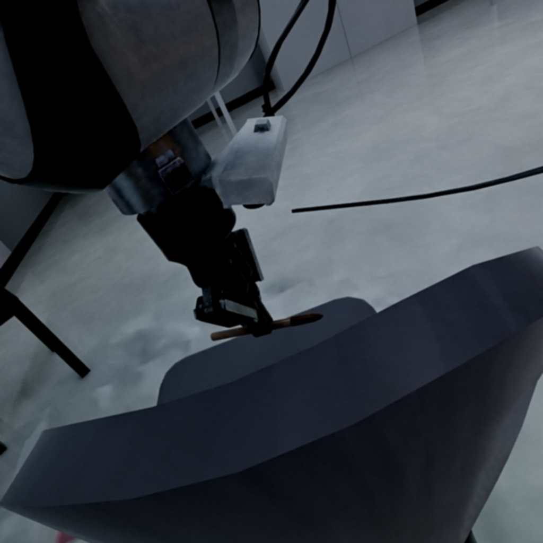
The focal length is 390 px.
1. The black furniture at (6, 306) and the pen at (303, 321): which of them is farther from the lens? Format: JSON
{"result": "black furniture"}
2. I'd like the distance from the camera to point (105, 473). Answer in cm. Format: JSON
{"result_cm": 15.3}
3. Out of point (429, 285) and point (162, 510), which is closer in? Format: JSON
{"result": "point (162, 510)"}
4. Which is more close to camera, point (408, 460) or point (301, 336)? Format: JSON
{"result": "point (408, 460)"}
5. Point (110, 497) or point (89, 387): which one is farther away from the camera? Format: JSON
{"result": "point (89, 387)"}
